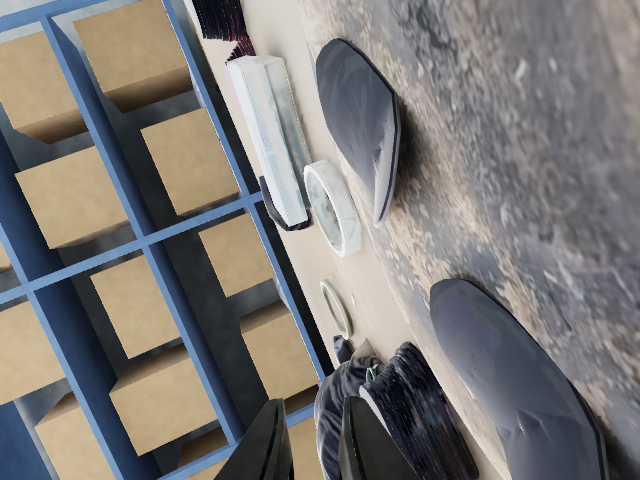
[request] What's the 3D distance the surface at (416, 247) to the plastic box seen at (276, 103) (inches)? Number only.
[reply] 9.2
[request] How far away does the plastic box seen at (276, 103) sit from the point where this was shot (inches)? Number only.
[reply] 16.8
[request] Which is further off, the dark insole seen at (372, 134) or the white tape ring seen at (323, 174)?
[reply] white tape ring
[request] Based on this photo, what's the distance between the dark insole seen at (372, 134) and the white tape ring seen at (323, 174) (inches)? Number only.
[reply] 6.3
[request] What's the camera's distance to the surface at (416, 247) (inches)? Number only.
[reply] 10.2
